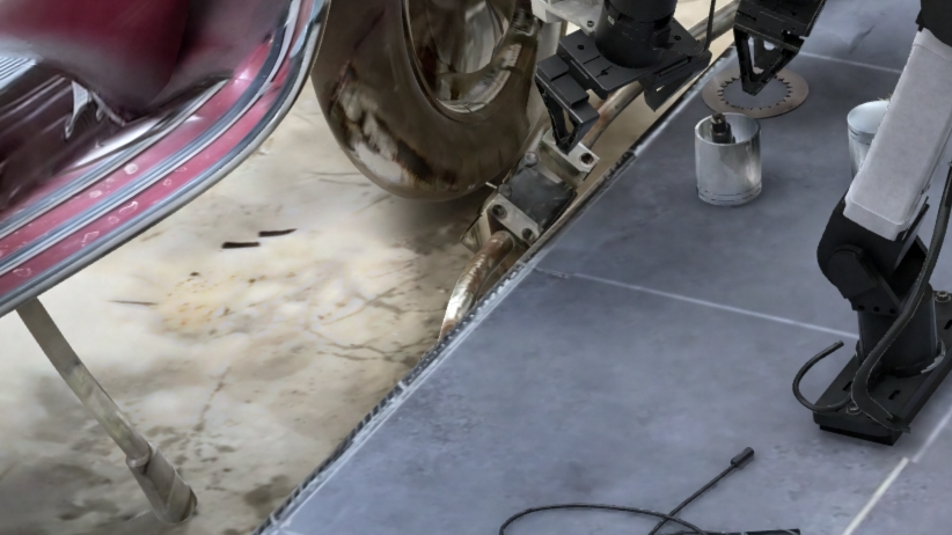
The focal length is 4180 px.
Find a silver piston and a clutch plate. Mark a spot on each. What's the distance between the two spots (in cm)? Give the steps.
Silver piston: at (734, 174), depth ≈ 361.0 cm
Clutch plate: at (792, 82), depth ≈ 380.6 cm
Difference in the image plane ≈ 9.9 cm
Depth difference = 380.6 − 361.0 = 19.6 cm
Straight-line distance = √(difference in the image plane² + depth difference²) = √(9.9² + 19.6²) = 22.0 cm
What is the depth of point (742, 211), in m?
3.620
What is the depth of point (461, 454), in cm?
332.4
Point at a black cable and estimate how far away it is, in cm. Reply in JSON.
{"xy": [736, 461], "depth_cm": 327.8}
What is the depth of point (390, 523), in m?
3.248
